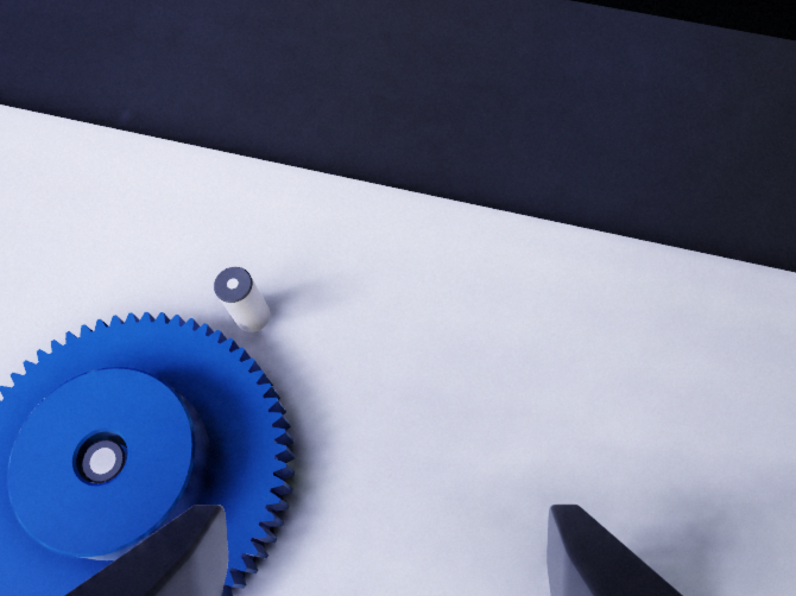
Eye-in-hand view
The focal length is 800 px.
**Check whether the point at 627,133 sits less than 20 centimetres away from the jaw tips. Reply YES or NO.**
YES

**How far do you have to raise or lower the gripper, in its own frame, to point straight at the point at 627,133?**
Up 4.5 centimetres

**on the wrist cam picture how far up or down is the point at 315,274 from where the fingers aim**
Up 1.8 centimetres

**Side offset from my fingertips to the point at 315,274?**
Left 2.0 centimetres

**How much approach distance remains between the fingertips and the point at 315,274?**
Approximately 7.0 centimetres

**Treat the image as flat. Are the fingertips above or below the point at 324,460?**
Below

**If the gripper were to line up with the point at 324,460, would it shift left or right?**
Left

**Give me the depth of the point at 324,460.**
Approximately 16.2 centimetres

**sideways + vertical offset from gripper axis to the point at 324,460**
Left 1.5 centimetres; down 1.3 centimetres

